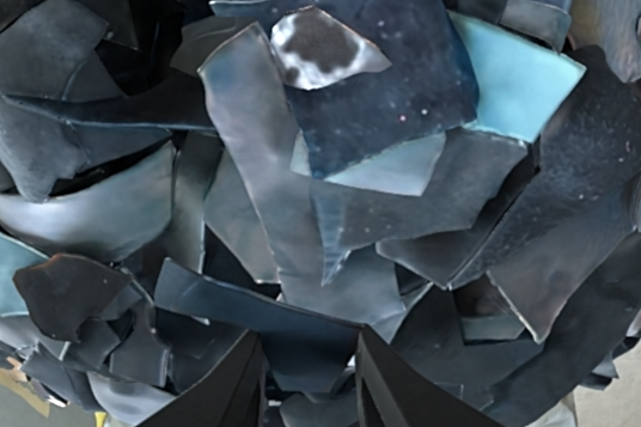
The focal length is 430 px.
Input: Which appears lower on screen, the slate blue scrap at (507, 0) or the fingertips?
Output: The fingertips
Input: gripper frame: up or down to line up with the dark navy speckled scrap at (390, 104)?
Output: Up
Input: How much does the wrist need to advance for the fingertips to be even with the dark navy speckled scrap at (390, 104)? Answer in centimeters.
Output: Roughly 2.0 centimetres
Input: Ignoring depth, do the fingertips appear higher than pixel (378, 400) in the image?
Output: Yes
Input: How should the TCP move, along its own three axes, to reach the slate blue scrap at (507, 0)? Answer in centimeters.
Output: 4.8 centimetres to the right, then 8.9 centimetres up, then 1.0 centimetres forward
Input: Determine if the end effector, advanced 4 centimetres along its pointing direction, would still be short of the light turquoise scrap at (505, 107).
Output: No
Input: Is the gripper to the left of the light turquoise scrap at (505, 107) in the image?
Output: Yes
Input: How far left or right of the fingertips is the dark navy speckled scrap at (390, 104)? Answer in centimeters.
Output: 2.1 centimetres to the right
